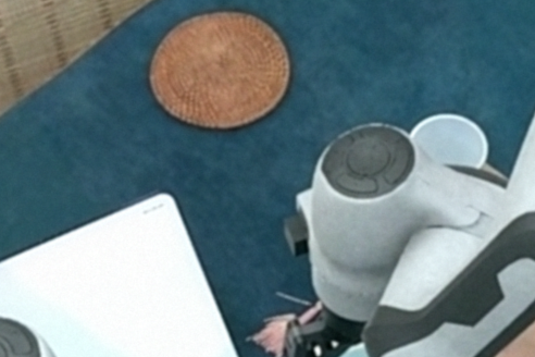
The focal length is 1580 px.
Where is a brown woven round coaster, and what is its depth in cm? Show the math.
Location: (238, 68)
Edge pixels: (151, 70), (289, 70)
Size in the image = 289 - 151 = 138 px
True size ≈ 15.2 cm
Depth = focal length × true size / size in the image = 1580 × 15.2 / 138 = 174.0 cm
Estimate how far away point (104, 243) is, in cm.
148.5
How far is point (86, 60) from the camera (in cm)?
176.4
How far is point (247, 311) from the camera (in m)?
1.610
